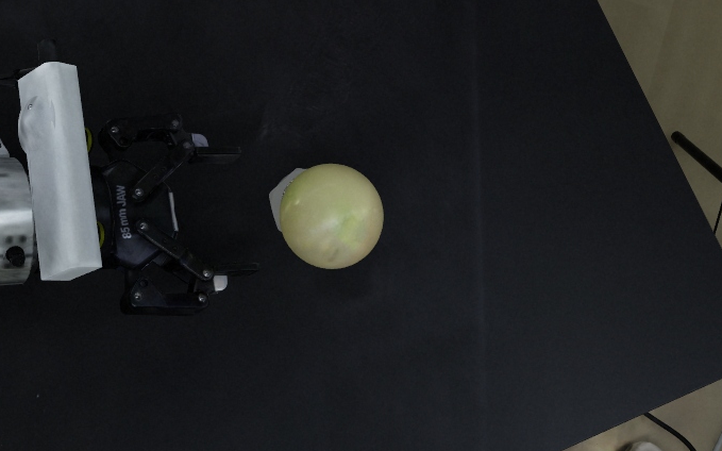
Between the point at 138,120 and the toy at 311,200, the distance is 16.0 centimeters.
The distance between the lens and the toy at 311,200 is 66.7 centimeters.
The estimated depth of the point at 138,120 from the camera is 73.8 centimeters.
The camera is separated from the point at 211,206 by 85.4 centimeters.
